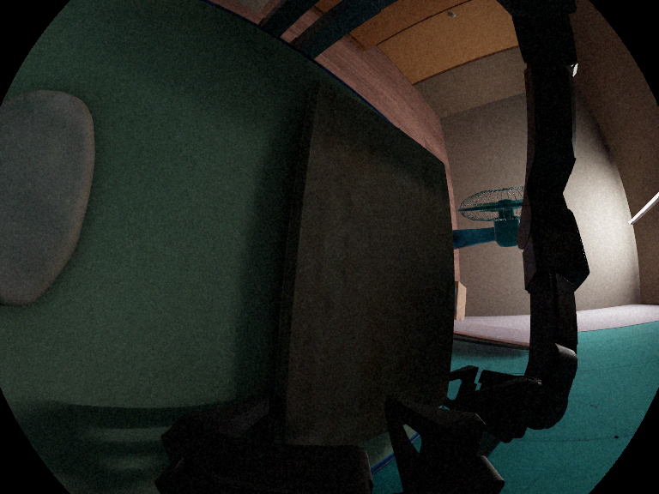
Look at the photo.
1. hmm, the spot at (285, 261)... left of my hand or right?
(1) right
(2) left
2
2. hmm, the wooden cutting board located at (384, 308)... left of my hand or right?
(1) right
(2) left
1
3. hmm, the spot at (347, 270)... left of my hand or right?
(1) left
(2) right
2
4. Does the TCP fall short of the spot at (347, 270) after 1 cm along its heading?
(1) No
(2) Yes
2
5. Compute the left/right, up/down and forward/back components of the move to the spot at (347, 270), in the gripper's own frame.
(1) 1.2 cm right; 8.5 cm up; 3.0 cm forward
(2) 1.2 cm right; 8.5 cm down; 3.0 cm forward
1
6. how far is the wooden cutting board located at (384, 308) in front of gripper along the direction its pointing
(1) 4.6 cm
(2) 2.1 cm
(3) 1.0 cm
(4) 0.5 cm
1
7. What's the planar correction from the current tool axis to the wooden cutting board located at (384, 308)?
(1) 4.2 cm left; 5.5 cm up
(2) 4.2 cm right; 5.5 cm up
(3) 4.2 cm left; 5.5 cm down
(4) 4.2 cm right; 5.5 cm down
2
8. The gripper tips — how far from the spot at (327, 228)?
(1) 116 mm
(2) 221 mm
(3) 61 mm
1
